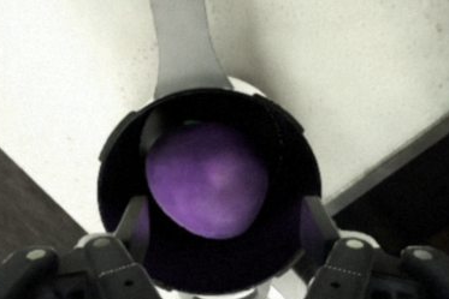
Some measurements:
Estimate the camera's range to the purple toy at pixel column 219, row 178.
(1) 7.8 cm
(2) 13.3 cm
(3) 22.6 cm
(3)
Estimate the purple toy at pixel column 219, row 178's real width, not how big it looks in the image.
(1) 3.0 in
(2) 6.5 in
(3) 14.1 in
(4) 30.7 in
(1)
